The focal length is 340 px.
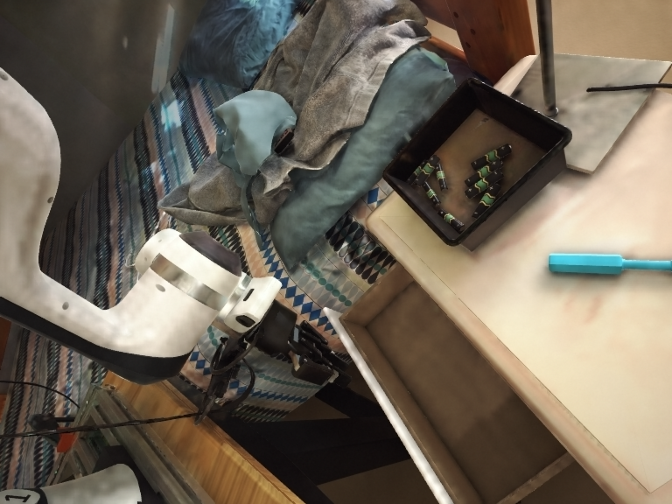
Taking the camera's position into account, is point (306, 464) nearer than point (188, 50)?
Yes

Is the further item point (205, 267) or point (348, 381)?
point (348, 381)

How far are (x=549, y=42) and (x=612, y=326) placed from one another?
11.78 inches

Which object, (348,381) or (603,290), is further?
(348,381)

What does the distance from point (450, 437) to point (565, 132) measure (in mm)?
460

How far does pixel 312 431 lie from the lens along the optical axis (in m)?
0.673

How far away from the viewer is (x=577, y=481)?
818mm

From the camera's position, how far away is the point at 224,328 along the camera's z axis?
480 millimetres

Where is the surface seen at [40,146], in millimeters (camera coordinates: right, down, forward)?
(-202, -72, 233)

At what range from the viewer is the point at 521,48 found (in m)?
0.511

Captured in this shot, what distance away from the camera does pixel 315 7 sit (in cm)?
68.3

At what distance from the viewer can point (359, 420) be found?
2.859 ft

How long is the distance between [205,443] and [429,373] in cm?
36.5

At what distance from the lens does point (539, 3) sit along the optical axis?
32.0 centimetres

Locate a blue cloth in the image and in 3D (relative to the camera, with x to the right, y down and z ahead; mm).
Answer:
[260,122], at (-137, -235, 616)

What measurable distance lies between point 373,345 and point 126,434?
412mm

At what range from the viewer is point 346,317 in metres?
0.635

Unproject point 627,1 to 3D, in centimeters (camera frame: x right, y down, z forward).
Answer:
(99.7, -85.7, 116.1)

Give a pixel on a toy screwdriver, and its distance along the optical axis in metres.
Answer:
(605,268), 0.351 metres

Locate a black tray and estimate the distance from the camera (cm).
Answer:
(481, 106), 46.2 cm
